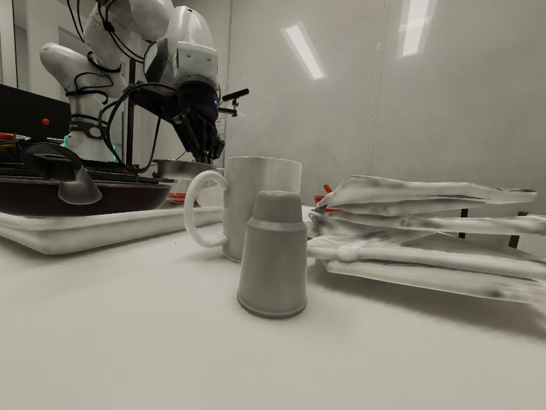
From this vantage point, how far off is the folded white cloths at pixel (411, 273)? -> 12.7 cm
From this vantage point, how far off is the small shaker at pixel (279, 279)? -> 10.8 cm
From this vantage point, how far off is the dark frying pan at pixel (67, 197)? -> 23.9 cm
From this vantage point, how far off is the folded towels at pixel (436, 248)? -> 15.1 cm
From this vantage point, how far off is the white mug at pixel (277, 172)? -> 17.3 cm
From this vantage point, how far off is the surface at (345, 176)? -> 128.3 cm
need distance the folded towels at pixel (436, 248) to the surface at (541, 125) -> 133.2 cm
